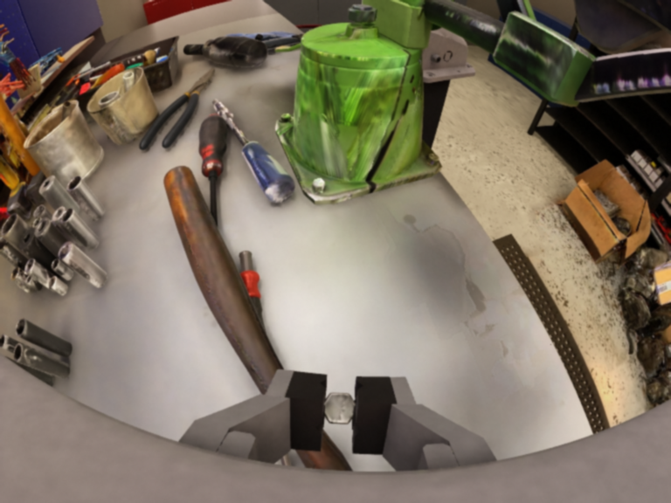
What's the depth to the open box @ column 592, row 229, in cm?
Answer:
118.6 centimetres
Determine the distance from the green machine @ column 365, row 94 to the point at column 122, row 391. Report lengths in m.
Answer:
0.312 metres
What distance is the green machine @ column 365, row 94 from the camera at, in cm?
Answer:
21.5 centimetres
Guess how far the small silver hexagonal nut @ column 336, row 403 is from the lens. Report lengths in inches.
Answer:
3.2 inches
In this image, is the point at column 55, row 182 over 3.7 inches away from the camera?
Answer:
Yes
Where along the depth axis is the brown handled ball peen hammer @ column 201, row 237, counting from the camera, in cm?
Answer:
21.2 centimetres
